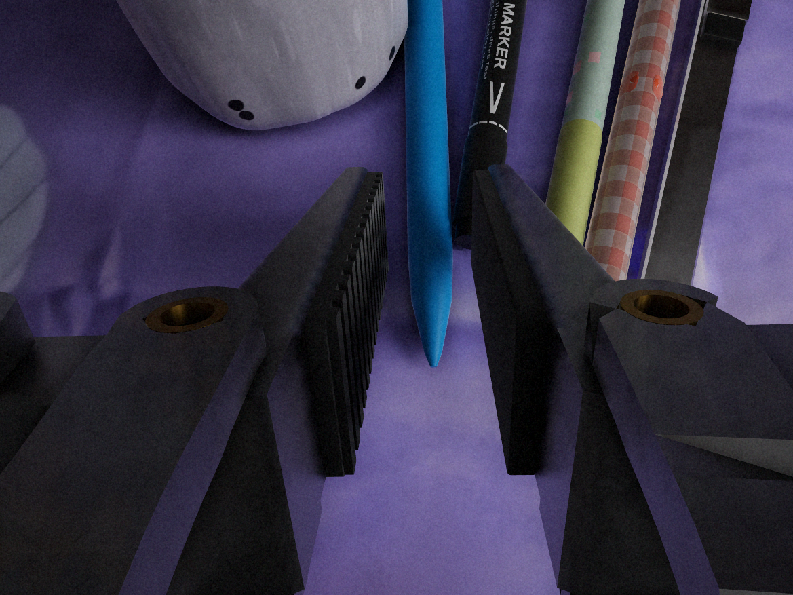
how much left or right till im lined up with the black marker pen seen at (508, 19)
right by 0.020 m
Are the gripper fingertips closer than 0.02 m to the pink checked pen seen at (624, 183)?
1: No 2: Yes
1
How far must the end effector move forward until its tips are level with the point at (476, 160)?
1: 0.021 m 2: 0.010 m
1
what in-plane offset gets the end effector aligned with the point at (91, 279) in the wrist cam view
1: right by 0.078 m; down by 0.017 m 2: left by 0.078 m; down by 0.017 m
2
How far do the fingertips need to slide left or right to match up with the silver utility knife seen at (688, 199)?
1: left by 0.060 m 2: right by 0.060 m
2
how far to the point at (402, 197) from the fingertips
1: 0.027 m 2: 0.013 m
1
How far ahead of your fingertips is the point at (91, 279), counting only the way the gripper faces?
0.012 m
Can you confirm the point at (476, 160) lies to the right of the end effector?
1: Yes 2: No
1
